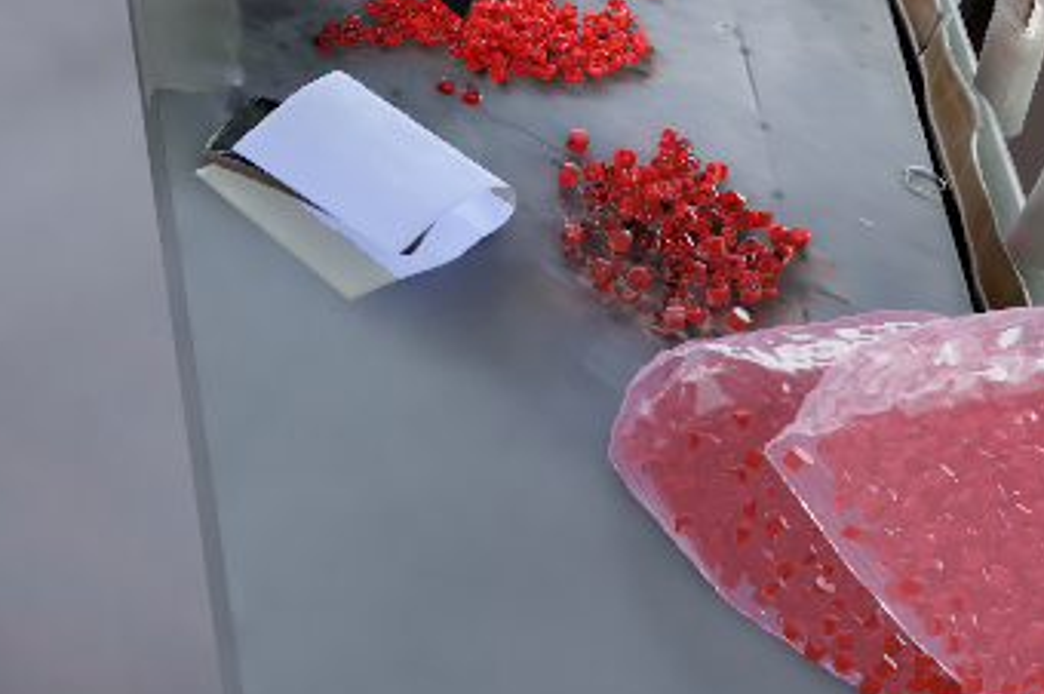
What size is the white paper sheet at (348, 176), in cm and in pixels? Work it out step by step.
Actual size ≈ 15.4 cm
Opposite edges: (271, 113), (450, 260)
Apparent size = sqrt((450 - 271)^2 + (260 - 113)^2) = 232 px
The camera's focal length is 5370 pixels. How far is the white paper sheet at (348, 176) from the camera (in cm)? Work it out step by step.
Depth = focal length * actual size / apparent size = 5370 * 15.4 / 232 = 356.5 cm
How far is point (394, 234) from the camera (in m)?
3.468
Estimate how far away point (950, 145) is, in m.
3.795
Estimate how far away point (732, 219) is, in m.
3.613
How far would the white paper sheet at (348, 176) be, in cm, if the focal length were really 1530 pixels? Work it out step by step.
Depth = focal length * actual size / apparent size = 1530 * 15.4 / 232 = 101.6 cm
